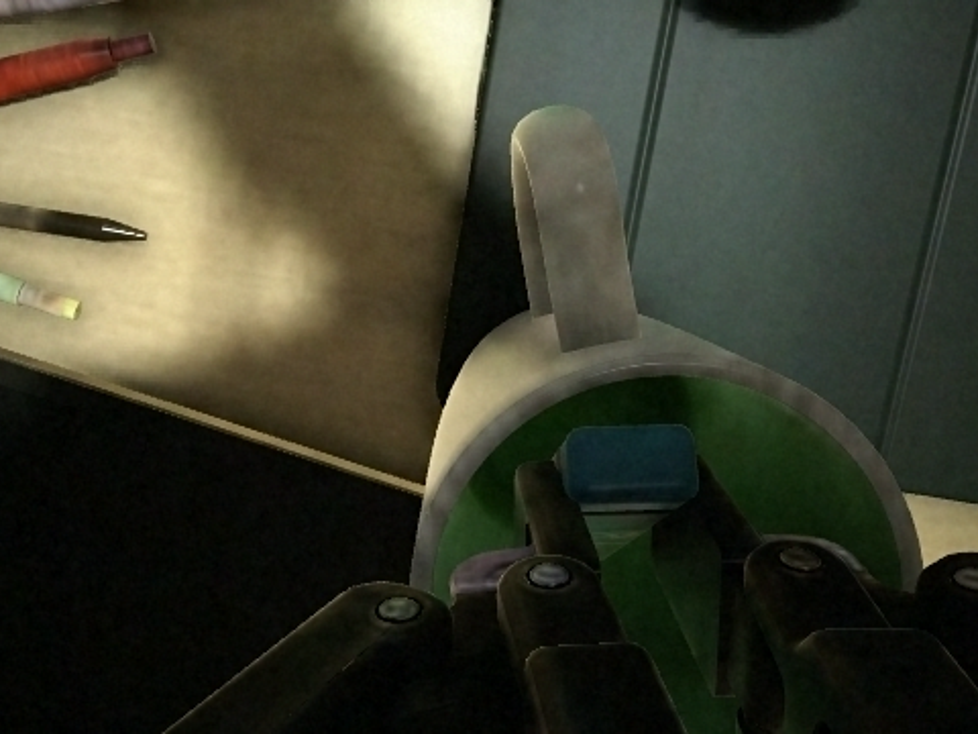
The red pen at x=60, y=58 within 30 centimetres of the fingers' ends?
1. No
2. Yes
2. Yes
